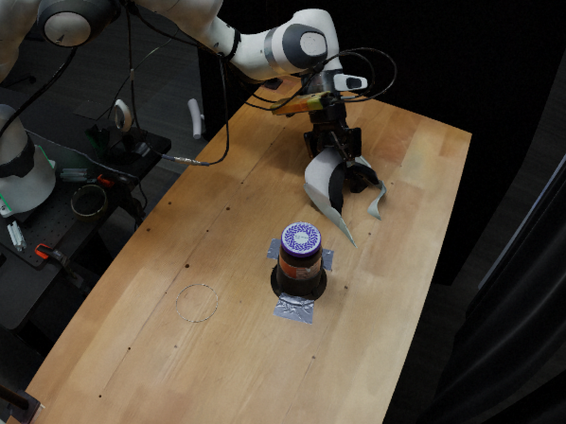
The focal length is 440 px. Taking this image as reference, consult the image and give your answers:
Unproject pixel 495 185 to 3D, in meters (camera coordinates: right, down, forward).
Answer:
(0.672, -0.099, 1.287)

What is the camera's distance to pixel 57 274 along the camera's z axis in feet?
2.790

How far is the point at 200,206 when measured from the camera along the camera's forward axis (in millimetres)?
932

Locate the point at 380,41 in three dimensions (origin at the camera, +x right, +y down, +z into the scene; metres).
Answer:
(0.246, -0.453, 1.080)

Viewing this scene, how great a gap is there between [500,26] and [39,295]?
47.51 inches

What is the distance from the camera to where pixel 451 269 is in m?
1.678

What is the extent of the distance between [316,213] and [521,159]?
2.338 feet

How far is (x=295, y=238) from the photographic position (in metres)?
0.712

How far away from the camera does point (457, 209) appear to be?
1.410m

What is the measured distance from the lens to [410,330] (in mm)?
744

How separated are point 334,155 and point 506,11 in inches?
21.91

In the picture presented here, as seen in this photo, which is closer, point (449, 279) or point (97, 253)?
point (97, 253)

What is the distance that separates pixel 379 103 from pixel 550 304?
2.349 ft

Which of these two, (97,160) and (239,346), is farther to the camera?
(97,160)

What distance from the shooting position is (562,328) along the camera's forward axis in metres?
0.562

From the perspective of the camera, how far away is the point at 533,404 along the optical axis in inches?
30.35
